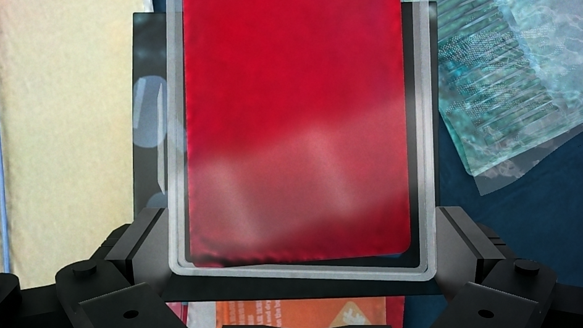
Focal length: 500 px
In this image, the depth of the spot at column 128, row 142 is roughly 0.309 m.
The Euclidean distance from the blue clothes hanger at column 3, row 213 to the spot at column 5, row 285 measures 0.242 m.
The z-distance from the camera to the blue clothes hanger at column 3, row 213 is 0.311 m.
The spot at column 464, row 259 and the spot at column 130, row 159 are 0.234 m apart.
